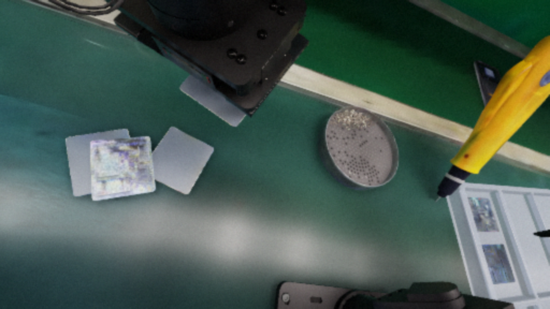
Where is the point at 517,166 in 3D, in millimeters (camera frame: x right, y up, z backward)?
(512, -26, -522)

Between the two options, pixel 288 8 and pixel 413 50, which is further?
pixel 413 50

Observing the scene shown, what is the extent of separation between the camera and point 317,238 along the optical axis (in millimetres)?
319

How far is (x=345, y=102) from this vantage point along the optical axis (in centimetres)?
41.0

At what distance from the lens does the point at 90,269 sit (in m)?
0.233

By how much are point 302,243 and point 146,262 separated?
0.574ft

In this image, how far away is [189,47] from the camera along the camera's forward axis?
0.130m

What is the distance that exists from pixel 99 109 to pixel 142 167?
0.086 metres

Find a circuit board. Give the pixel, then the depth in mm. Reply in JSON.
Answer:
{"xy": [109, 164], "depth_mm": 262}

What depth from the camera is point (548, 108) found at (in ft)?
2.208

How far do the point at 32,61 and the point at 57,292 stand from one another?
9.73 inches

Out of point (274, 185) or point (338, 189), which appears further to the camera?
point (338, 189)

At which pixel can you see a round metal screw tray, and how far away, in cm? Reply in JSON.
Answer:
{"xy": [372, 149], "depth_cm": 38.6}

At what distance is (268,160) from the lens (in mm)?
333

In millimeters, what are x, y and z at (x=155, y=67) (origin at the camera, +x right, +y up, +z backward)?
(-157, 115, -324)

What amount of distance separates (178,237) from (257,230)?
0.289 ft

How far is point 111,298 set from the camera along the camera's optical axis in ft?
0.758

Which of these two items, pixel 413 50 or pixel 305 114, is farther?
pixel 413 50

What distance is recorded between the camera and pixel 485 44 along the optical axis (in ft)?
2.220
